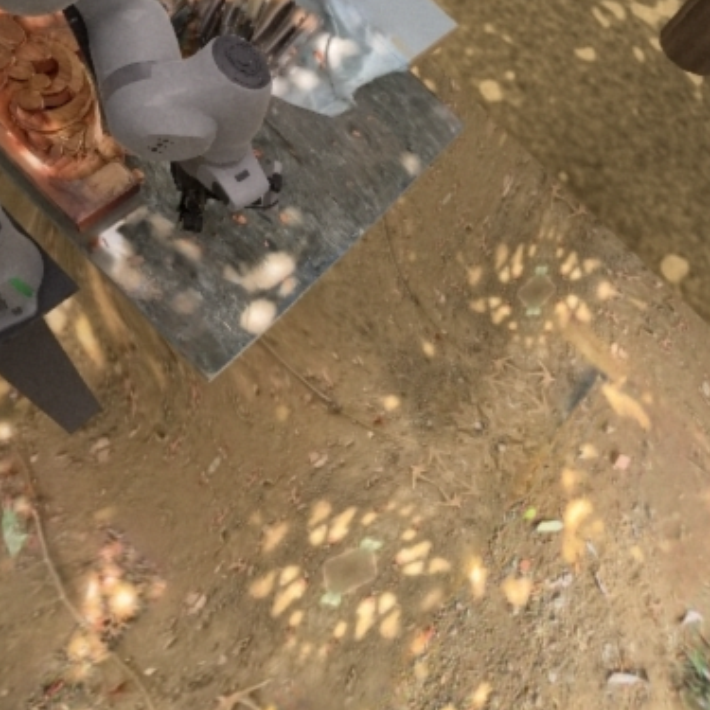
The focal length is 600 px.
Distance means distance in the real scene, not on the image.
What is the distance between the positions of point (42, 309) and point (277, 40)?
2.134 feet

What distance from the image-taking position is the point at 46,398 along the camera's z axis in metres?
1.310

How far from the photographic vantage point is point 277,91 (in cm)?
109.0

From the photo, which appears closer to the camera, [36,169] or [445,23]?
[36,169]

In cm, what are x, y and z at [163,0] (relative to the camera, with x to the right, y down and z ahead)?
(-35.3, -65.3, 105.3)

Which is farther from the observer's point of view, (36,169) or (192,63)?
(36,169)

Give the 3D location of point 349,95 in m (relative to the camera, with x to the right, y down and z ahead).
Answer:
(-0.013, -0.503, 1.133)

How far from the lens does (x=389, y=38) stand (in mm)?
1198

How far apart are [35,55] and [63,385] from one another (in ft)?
2.288

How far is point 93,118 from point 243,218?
292 mm

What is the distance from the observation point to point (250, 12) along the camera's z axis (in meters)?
1.089

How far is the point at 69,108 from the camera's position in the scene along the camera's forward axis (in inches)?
36.71

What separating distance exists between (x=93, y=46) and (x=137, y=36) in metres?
0.054

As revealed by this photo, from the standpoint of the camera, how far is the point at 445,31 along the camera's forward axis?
1.246m

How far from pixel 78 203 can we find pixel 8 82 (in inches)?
9.73

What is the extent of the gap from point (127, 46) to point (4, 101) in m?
0.465

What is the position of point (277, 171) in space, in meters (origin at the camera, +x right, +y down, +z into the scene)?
(-0.112, -0.263, 0.836)

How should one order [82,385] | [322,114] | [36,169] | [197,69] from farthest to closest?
1. [82,385]
2. [322,114]
3. [36,169]
4. [197,69]

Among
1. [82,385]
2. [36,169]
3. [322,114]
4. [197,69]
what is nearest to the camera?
[197,69]

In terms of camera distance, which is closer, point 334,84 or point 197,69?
point 197,69

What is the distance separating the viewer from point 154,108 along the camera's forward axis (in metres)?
0.589

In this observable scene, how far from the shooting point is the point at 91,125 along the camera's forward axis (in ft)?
3.073

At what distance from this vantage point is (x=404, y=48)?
3.945 ft
